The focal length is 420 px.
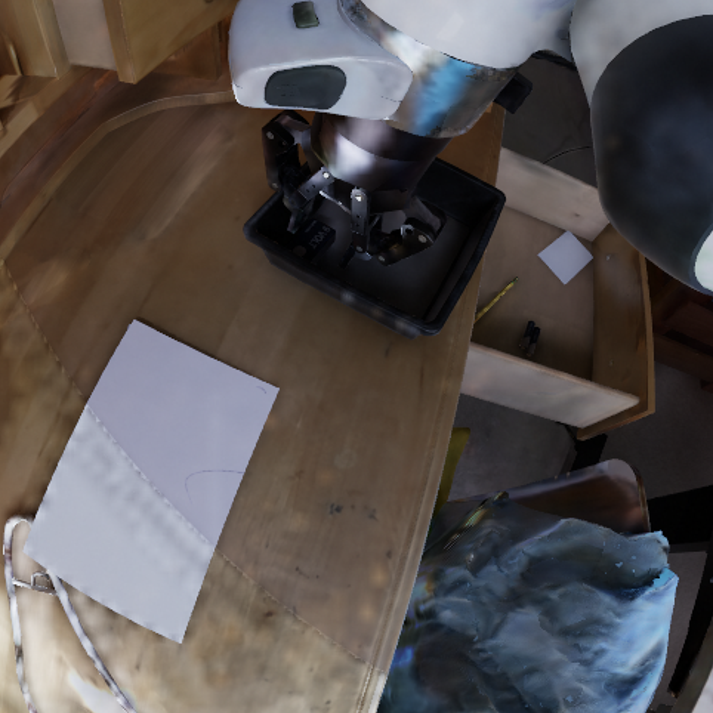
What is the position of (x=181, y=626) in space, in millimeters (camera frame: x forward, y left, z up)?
(238, 126, -192)

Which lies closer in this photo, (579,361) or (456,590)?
(456,590)

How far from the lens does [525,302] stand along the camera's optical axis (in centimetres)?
54.8

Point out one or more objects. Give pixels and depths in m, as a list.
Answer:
- white card (567, 262): 0.582 m
- white paper (108, 482): 0.266 m
- blue cloth (570, 679): 0.209 m

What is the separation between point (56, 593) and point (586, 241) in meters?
0.812

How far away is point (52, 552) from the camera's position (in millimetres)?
237

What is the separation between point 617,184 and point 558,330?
1.619ft

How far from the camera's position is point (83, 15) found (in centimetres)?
17.1

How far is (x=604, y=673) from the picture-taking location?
201mm

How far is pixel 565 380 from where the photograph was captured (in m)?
0.397

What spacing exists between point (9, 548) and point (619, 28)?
1.519 ft

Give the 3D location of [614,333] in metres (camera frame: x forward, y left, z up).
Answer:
(0.483, -0.342, 0.023)

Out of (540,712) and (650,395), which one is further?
(650,395)

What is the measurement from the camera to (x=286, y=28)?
0.127 meters

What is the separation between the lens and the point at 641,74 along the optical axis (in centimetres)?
6.9

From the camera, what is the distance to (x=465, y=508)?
0.420 m

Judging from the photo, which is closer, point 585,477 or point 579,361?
point 585,477

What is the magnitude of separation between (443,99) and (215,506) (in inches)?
11.09
